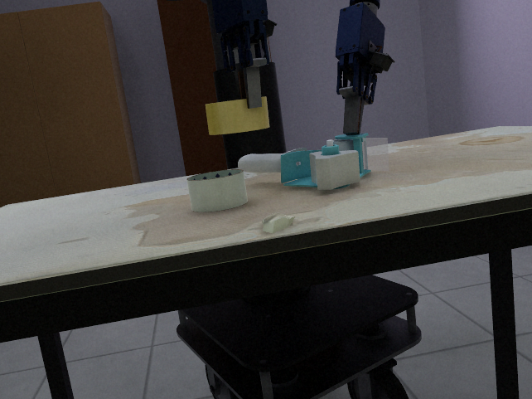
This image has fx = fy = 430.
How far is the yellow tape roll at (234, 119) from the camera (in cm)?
65.2
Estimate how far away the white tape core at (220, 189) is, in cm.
58.8
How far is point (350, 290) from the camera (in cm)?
110.7
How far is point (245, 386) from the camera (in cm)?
93.5
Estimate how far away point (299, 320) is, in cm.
99.1
